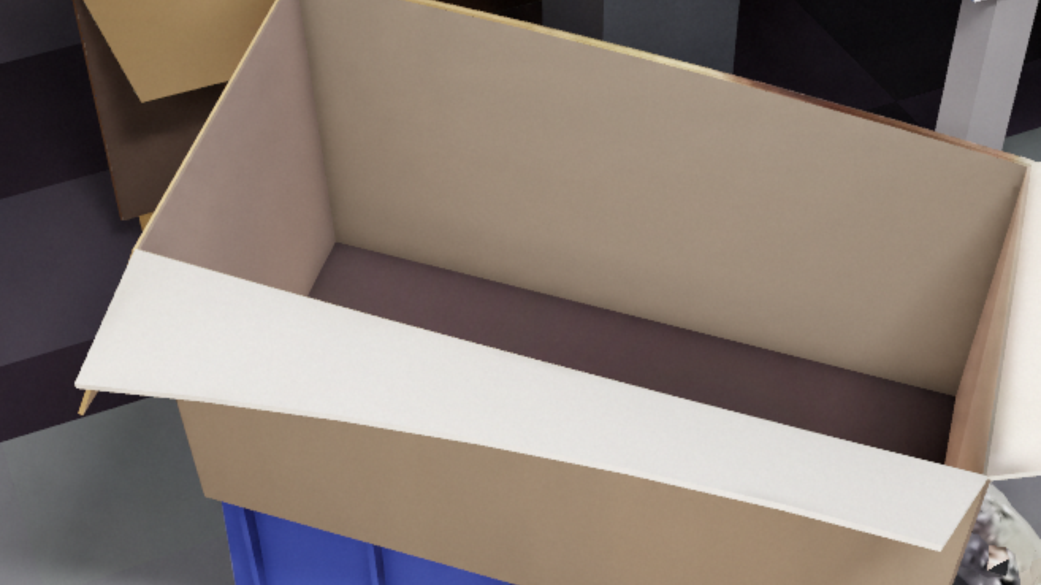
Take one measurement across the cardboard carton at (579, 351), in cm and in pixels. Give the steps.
True span: about 42.9 cm
Edge pixels: (514, 583), (663, 55)
Apparent span = sqrt((663 - 514)^2 + (583 - 55)^2) = 549 px
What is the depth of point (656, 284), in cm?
143.9
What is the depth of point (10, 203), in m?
2.08
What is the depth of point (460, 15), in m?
1.30
